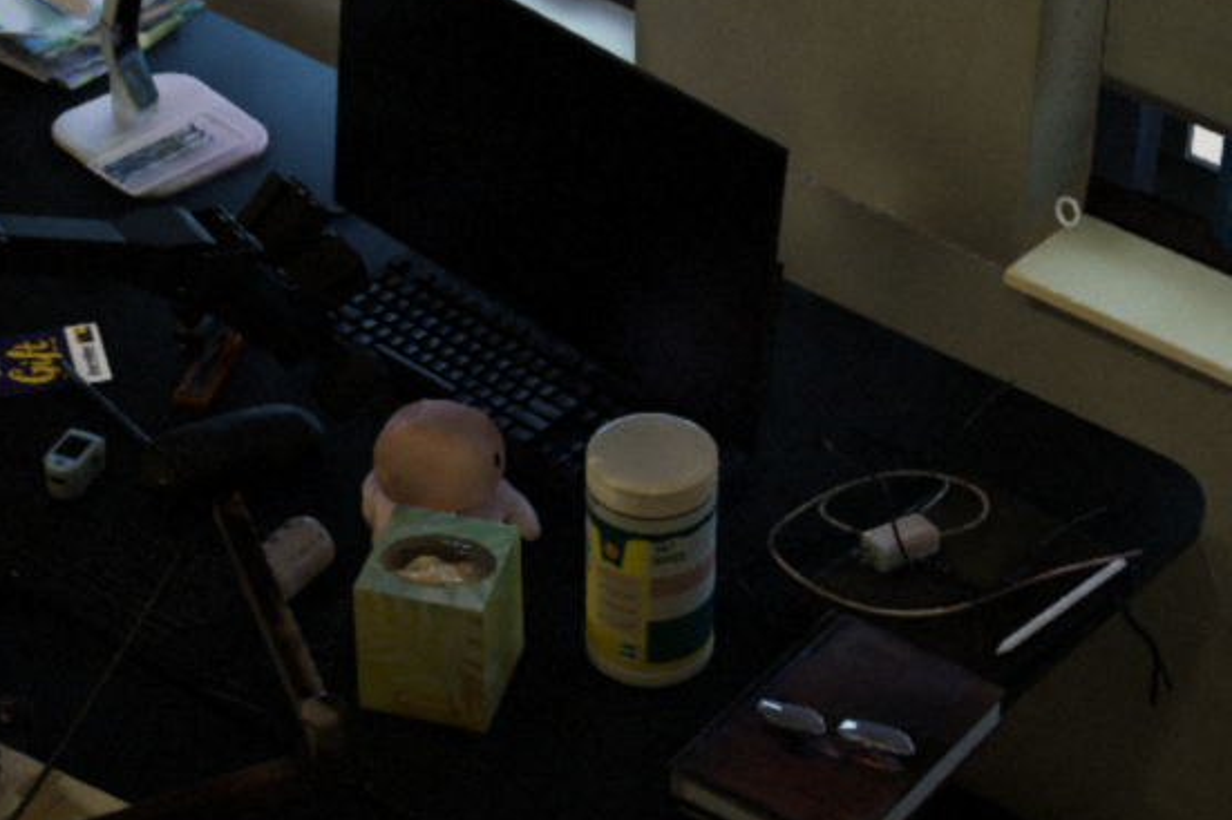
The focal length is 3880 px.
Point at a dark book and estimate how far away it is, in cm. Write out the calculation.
Location: (886, 673)
Edges: (763, 672), (914, 817)
Span in the image = √((914 - 763)² + (817 - 672)²) = 209 px
Actual span ≈ 17.6 cm
Depth = focal length · actual span / span in the image = 3880 · 17.6 / 209 = 326.7 cm
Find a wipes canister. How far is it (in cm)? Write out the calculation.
Location: (656, 644)
Edges: (586, 586), (713, 588)
Span in the image = √((713 - 586)² + (588 - 586)²) = 127 px
Actual span ≈ 10.6 cm
Depth = focal length · actual span / span in the image = 3880 · 10.6 / 127 = 323.8 cm
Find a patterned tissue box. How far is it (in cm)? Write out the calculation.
Location: (461, 577)
Edges: (419, 719), (456, 516)
Span in the image = √((456 - 419)² + (719 - 516)²) = 206 px
Actual span ≈ 17.1 cm
Depth = focal length · actual span / span in the image = 3880 · 17.1 / 206 = 322.1 cm
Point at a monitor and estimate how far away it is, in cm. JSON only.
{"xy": [633, 231], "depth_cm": 337.5}
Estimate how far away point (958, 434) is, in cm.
351.5
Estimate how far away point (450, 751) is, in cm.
319.3
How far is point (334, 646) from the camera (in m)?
3.300
